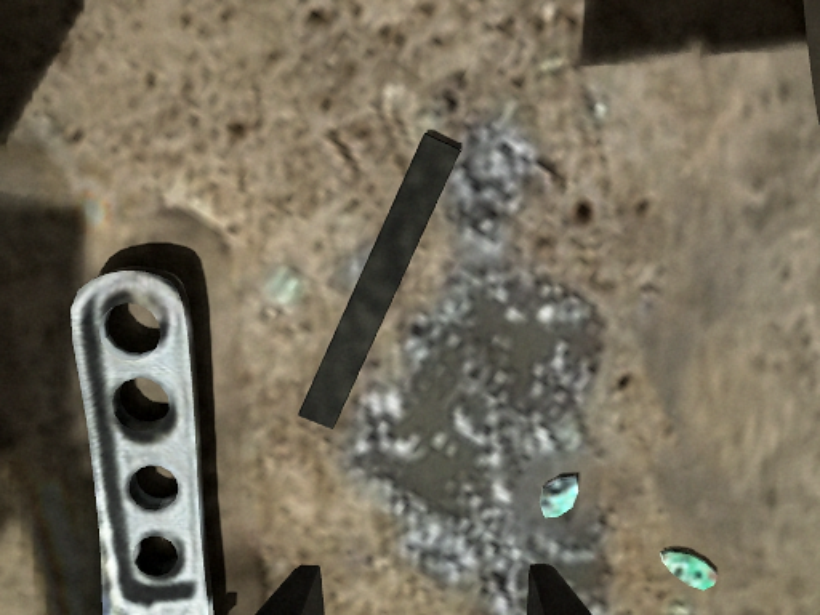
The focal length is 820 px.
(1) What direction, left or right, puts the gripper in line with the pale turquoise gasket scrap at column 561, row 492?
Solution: right
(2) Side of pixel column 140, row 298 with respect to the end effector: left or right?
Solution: left
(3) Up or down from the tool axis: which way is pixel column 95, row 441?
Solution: down
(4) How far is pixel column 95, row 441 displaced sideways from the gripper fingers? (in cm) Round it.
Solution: 9 cm left
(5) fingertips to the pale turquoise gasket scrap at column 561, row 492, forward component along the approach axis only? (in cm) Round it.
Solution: 11 cm
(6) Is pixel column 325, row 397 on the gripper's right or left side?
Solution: left
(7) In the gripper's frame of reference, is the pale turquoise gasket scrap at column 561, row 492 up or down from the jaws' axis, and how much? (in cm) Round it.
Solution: 7 cm down
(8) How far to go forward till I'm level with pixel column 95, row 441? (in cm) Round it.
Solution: 9 cm
